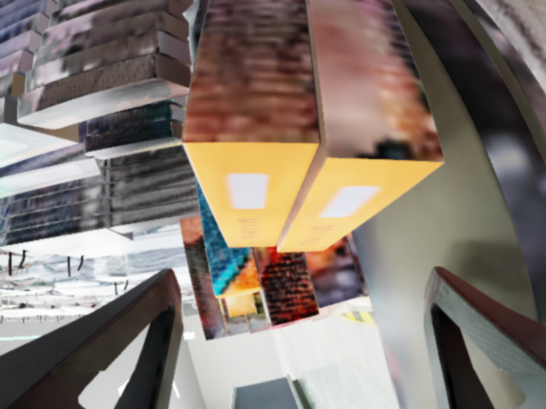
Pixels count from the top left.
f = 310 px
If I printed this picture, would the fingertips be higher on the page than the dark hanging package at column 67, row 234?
no

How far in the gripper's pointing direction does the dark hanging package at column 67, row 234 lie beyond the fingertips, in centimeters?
about 18.5 centimeters

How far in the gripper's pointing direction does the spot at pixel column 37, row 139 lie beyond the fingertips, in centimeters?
about 11.0 centimeters

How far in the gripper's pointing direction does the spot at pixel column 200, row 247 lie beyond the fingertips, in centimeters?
about 23.1 centimeters

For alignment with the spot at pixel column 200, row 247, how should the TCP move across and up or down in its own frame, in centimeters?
13.1 centimeters to the left / 17.0 centimeters down

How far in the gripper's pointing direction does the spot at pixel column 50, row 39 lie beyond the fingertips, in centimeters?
about 12.9 centimeters

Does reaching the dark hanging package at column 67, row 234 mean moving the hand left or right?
left

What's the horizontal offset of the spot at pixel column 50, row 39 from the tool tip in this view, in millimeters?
193 millimeters to the left

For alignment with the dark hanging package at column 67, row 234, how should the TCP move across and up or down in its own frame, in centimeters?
30.5 centimeters to the left / 12.3 centimeters down

